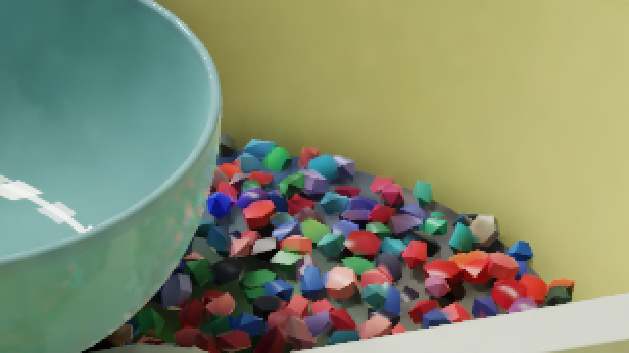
The depth of the point at (x=99, y=45) is 220mm.
The camera is separated from the point at (x=225, y=64) by 257mm.
The estimated depth of the point at (x=52, y=327) from the camera is 169mm.
The distance from the camera to the point at (x=9, y=309) is 162mm.
As the crow flies, the point at (x=148, y=182) to the point at (x=9, y=309) is 56mm.
The 3D distance between the point at (x=225, y=64) and the point at (x=188, y=101) comes to 51mm.
